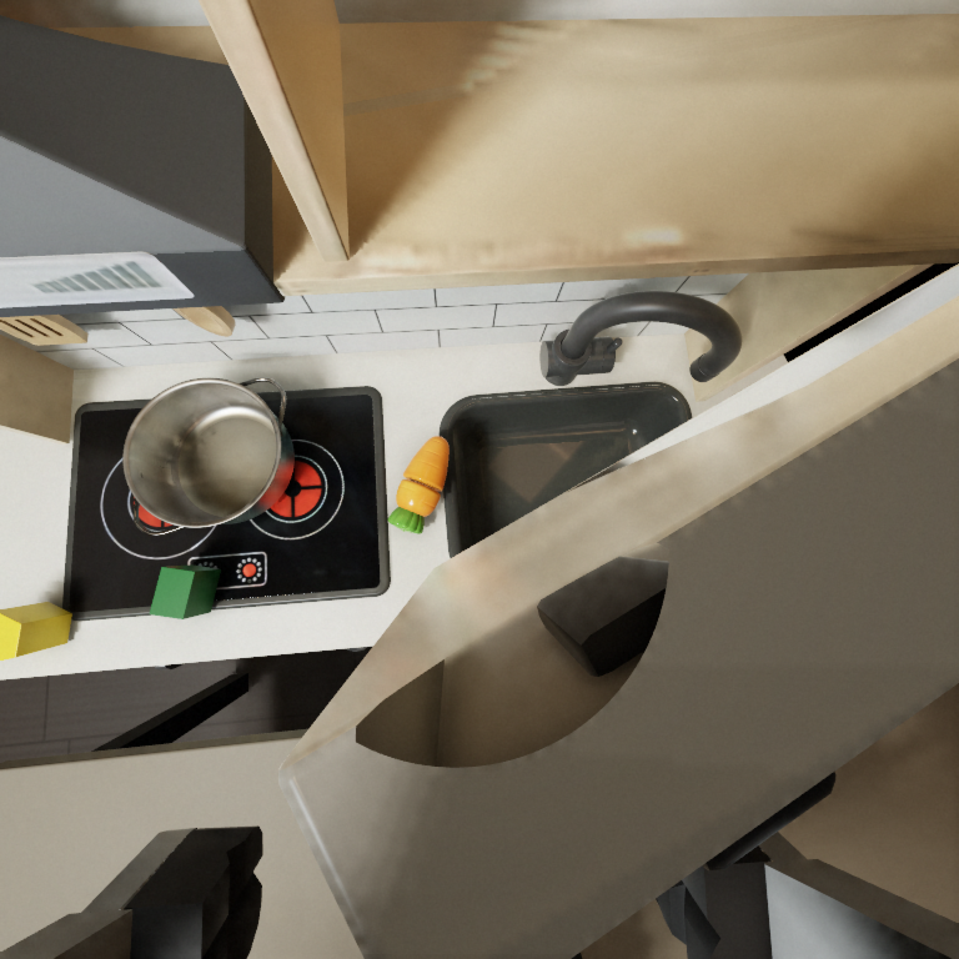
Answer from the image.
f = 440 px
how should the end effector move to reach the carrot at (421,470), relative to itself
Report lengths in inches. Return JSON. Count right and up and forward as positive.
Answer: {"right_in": -1.2, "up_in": 4.0, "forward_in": 11.3}
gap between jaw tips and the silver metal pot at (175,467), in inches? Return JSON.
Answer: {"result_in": 16.5}
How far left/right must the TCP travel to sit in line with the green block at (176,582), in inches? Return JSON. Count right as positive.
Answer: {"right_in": -8.5}
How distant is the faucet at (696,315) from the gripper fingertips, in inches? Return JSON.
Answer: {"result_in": 12.2}
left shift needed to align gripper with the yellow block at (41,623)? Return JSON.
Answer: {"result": true}
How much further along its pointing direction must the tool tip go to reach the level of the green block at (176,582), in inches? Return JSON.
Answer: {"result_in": 11.0}
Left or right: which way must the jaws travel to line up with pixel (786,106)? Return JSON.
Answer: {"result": "right"}
